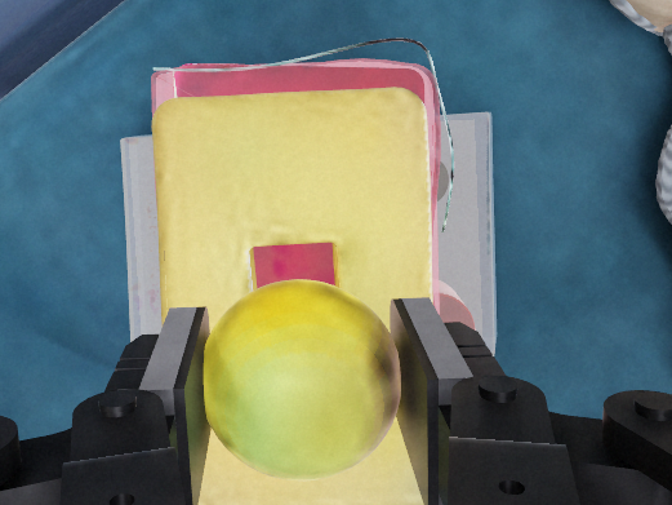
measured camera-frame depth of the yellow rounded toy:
13.3 cm
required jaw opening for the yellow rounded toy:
3.3 cm
